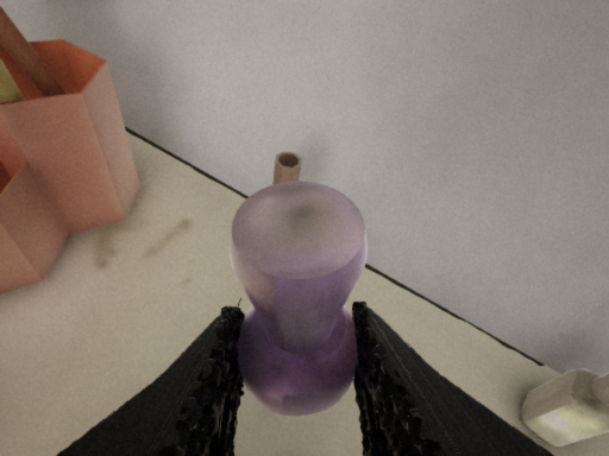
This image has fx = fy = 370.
(1) Range to the brown pencil seen at x=33, y=70? I need it in millimeters.
Solution: 180
(2) What's the distance to the nail polish bottle seen at x=571, y=399 from the camera position? I need it in millimeters.
Solution: 157
(3) From where the camera is, is point x=24, y=248 the more distant one compared to point x=489, y=150?
Solution: Yes
(4) Which is closer: point x=16, y=229, point x=526, y=130?
Solution: point x=526, y=130
(5) In this picture, how far from the camera is point x=566, y=94? I need it in millimeters.
Solution: 125
(6) Range to point x=308, y=390? I need it in millimeters.
Solution: 87
(7) Measure the straight-line distance from the brown pencil seen at x=33, y=70 to the nail polish bottle seen at x=571, y=399. I need it in millimeters.
Solution: 285
(8) From the camera, how far is point x=177, y=251? I need it in millimeters.
Solution: 220
